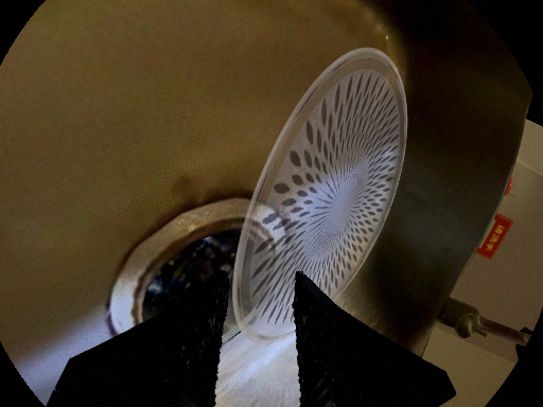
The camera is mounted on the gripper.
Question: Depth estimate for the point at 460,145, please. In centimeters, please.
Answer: Depth: 16.6 centimeters.

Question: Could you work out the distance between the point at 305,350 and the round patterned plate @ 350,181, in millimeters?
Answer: Around 130 millimeters, point to point.

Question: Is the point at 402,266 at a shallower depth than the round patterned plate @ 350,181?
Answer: no

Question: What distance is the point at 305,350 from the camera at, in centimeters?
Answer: It's roughly 6.6 centimeters from the lens.

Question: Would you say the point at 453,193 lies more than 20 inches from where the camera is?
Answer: no

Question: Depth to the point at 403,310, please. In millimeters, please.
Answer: That's 240 millimeters.

